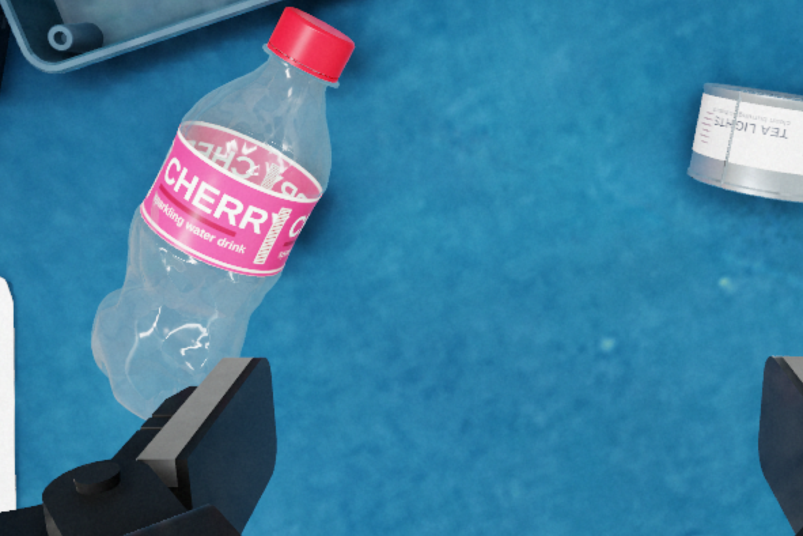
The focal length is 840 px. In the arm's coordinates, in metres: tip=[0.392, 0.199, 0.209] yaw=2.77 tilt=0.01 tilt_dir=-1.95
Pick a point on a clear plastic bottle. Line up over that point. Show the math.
Clear plastic bottle: pixel (216, 172)
Going straight down, the gripper lands at: (516, 179)
Gap right in the picture ~ -0.109 m
Gap up in the picture ~ 0.013 m
Picture right, in the arm's axes = (cos(yaw), sin(yaw)) = (cos(2.77), sin(2.77)) = (-0.932, 0.363)
Picture up, in the arm's axes = (-sin(yaw), cos(yaw)) = (-0.363, -0.932)
Move = gap right * picture right + gap up * picture up = -0.109 * (-0.932, 0.363) + 0.013 * (-0.363, -0.932) = (0.097, -0.052) m
Goal = tip + move = (0.392, 0.199) + (0.097, -0.052) = (0.489, 0.147) m
Length of the move = sqrt(0.097**2 + (-0.052)**2) = 0.110 m
Already lined up (within 0.02 m)? 0.110 >= 0.02, so no
